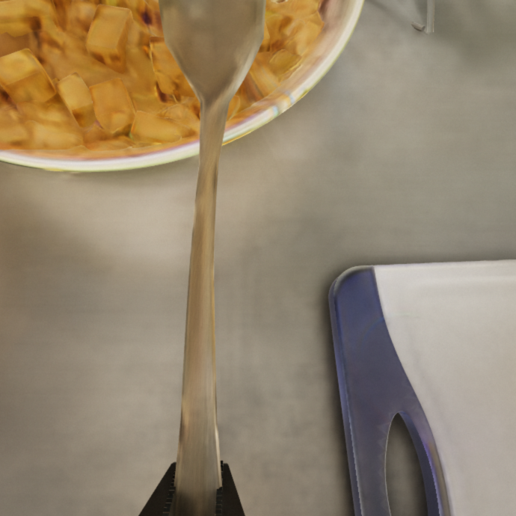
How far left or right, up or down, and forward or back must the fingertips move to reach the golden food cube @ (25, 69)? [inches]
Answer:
3.3in to the left / 4.6in up / 3.7in forward
